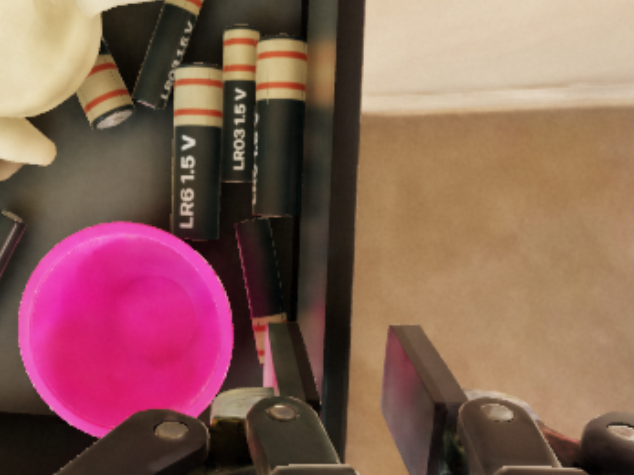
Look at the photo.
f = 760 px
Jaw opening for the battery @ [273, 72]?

It's about 14 millimeters across.

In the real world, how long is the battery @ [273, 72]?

It's 49 millimeters long.

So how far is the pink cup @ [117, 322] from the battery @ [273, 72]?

Just about 87 millimeters.

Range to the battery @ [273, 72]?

It's 209 millimeters away.

